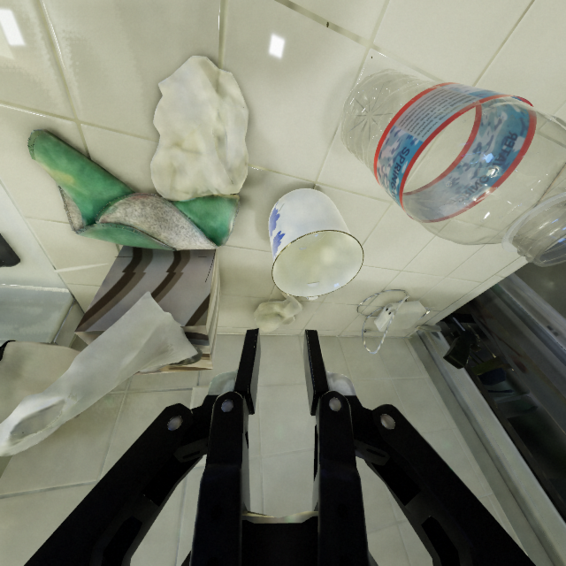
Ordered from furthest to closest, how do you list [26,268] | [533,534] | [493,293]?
[493,293] → [533,534] → [26,268]

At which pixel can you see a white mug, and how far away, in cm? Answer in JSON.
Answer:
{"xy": [308, 228], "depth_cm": 18.6}

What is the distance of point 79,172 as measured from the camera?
7.91 inches

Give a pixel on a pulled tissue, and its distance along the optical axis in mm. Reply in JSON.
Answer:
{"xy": [143, 327], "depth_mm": 167}

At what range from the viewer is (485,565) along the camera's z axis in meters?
0.053

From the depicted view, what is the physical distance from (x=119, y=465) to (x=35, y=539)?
376 millimetres

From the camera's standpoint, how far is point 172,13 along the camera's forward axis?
14.8 centimetres

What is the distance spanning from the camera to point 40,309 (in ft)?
1.056

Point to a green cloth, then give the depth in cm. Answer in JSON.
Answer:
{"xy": [91, 214], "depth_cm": 22.6}

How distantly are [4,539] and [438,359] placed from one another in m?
0.835

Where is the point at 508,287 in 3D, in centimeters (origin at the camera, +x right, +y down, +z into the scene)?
(116.3, 2.5, 112.1)

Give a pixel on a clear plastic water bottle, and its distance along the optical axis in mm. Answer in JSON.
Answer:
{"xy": [449, 149], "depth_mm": 96}

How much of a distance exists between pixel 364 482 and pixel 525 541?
12.82 inches

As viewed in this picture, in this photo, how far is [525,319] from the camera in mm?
1039

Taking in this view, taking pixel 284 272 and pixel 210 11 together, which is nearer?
pixel 210 11

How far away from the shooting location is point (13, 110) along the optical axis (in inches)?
6.80

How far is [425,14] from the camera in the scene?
6.43 inches

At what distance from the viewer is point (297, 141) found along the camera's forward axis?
215 mm

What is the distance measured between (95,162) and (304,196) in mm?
202

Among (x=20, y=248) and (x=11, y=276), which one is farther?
(x=11, y=276)

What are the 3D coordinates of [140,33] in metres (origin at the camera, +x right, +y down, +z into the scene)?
(-0.100, -0.175, 0.152)
